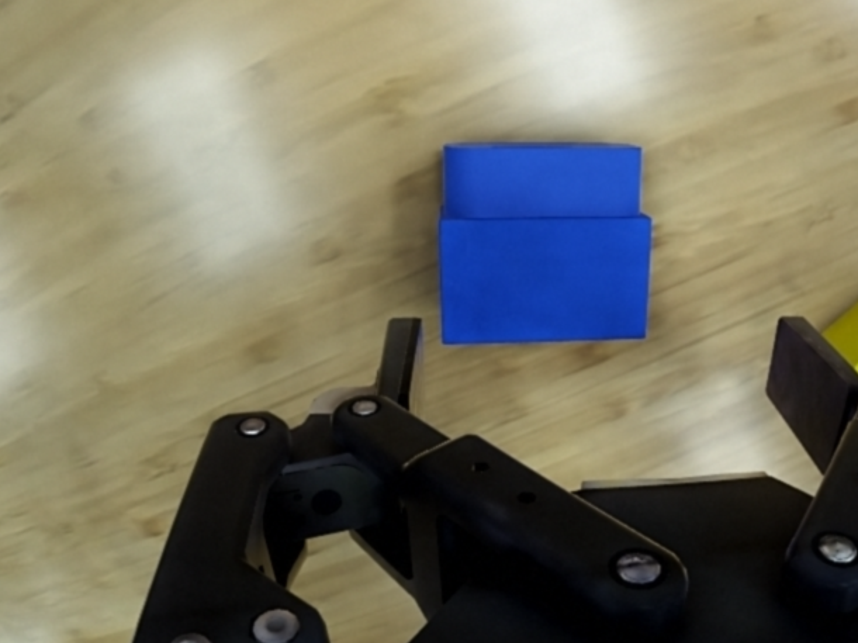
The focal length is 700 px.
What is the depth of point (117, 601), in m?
0.265
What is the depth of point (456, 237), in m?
0.199
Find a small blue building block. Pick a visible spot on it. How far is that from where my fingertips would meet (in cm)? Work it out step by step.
Where the fingertips would meet: at (598, 335), depth ≈ 17.4 cm
Small blue building block: at (514, 231), depth ≈ 20.0 cm
Forward = object depth − fingertip depth = 20.0 − 17.4 = 2.6 cm
Right of the fingertips ≈ -2.1 cm
Down from the fingertips ≈ -2.9 cm
Straight-line distance = √(forward² + right² + down²) = √(2.6² + (-2.1)² + (-2.9)²) = 4.4 cm
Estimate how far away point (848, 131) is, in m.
0.231
